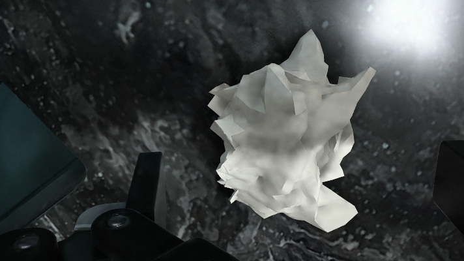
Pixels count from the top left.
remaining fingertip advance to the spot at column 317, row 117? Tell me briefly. Close to 0.3 inches.
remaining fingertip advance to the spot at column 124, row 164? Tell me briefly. Close to 1.7 inches.
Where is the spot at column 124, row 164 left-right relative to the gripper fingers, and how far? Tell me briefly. That's 2.5 inches left.
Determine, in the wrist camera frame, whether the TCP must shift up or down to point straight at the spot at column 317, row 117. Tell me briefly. Up, toward the spot at column 317, row 117.
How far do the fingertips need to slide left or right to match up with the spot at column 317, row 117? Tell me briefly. Approximately 0.4 inches right.
